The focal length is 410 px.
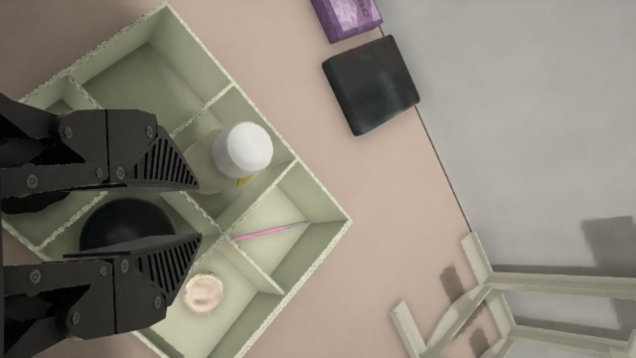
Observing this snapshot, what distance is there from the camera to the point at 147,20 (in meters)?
0.284

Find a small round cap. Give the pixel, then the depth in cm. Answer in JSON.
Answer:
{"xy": [194, 297], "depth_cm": 31.6}

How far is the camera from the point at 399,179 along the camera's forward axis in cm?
48.3

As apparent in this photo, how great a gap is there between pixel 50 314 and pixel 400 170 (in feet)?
1.364

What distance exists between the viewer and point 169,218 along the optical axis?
31.3 cm

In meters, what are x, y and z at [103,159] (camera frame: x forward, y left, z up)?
(0.129, 0.067, 0.006)

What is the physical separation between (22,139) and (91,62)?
0.643 ft

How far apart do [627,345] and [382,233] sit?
0.764 feet

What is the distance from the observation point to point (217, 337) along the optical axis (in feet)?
1.092

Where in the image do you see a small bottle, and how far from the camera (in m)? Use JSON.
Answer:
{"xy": [236, 163], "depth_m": 0.267}

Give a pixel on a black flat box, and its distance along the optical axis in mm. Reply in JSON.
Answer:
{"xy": [371, 75], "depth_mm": 458}

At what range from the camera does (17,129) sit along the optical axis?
10.1cm

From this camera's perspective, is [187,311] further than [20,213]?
Yes

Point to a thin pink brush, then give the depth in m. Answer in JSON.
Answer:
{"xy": [273, 231], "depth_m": 0.371}

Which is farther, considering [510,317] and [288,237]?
[510,317]

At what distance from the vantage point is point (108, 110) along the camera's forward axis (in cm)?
13.3

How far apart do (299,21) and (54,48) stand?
22.9 cm

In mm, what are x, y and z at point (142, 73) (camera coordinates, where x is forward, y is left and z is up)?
(330, 141, 85)

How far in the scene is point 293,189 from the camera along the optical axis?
0.370 meters

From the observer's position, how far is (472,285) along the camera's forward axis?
0.530 m

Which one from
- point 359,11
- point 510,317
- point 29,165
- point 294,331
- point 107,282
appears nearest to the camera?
point 29,165
